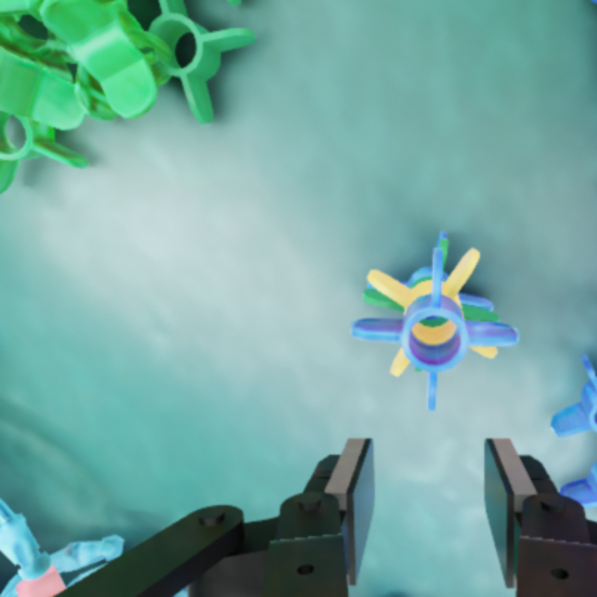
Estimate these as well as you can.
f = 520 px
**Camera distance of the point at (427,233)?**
Around 231 mm.

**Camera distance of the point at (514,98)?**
Around 208 mm.

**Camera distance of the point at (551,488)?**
Around 114 mm.

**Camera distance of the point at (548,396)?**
Around 237 mm.

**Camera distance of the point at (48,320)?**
Around 285 mm.

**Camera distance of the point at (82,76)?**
Around 223 mm.

